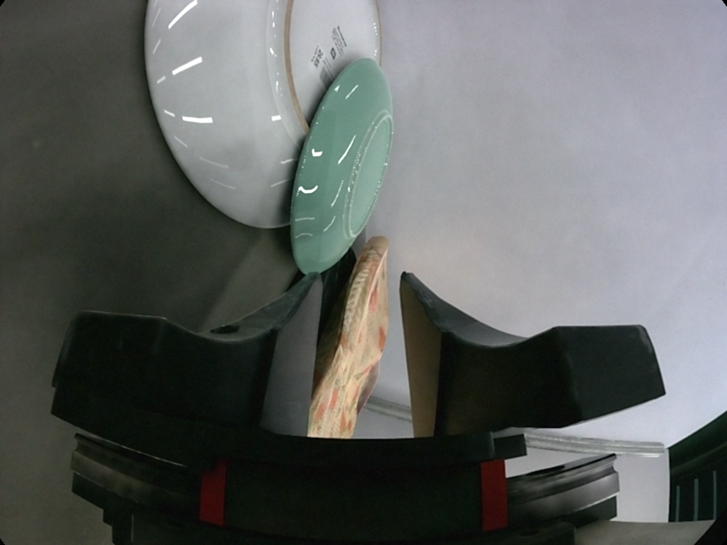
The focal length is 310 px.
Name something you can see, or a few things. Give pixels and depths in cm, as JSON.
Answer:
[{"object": "teal green plate", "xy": [338, 208], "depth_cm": 16.3}]

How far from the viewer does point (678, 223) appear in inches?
8.00

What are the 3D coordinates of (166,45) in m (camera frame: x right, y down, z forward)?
(-0.063, -0.072, 0.066)

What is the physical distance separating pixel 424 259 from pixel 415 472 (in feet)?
1.145

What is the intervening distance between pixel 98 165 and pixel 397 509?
109 mm

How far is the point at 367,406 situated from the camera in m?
0.672

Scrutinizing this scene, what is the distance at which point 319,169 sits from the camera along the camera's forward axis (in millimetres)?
137

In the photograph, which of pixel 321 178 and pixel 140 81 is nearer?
pixel 140 81

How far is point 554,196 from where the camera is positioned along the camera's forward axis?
0.255 meters

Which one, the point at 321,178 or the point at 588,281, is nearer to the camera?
the point at 321,178

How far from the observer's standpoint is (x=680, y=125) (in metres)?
0.149

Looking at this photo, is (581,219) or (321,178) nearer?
(321,178)

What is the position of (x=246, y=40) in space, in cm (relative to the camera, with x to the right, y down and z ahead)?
(-4.2, -8.2, 8.3)

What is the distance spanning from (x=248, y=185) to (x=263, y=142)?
0.78 inches

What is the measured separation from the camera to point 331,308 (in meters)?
0.261

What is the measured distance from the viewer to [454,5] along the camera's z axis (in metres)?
0.174

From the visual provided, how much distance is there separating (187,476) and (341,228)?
0.160 metres

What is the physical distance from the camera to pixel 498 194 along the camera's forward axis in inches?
10.94
